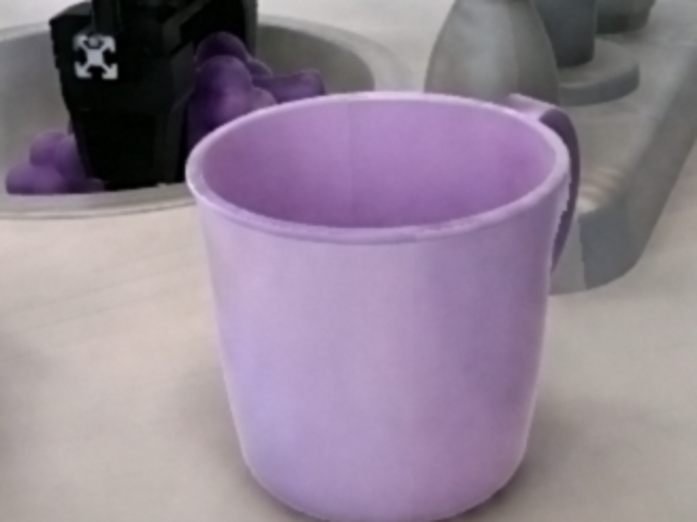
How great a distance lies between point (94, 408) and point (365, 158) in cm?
6.0

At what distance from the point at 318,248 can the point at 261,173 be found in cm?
4.1

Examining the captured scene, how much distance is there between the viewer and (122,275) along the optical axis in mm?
256

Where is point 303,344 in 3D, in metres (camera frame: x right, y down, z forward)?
(-0.006, 0.011, 0.167)

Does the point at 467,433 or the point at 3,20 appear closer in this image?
the point at 467,433

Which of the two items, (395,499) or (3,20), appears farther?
(3,20)

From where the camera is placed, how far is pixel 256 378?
0.17m

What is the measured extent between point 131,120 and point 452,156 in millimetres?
147

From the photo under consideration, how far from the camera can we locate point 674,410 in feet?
0.68

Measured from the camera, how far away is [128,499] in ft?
0.63

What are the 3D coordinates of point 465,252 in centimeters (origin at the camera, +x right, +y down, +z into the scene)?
(1.4, -0.1, 16.0)

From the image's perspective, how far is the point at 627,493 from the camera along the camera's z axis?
0.620 feet

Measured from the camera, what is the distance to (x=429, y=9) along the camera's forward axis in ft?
1.38

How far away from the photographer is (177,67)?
0.31 meters

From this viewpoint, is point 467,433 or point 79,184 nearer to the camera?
point 467,433

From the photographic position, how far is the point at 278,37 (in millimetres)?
405

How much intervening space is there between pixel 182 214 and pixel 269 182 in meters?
0.09
